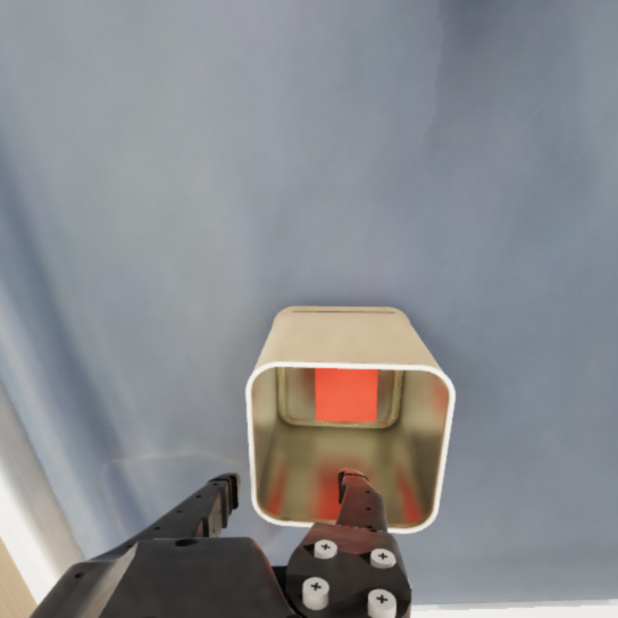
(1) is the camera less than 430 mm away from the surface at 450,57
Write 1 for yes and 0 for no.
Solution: 1
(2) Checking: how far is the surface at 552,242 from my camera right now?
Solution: 200 mm.
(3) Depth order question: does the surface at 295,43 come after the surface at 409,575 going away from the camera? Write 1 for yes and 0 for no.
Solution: 0
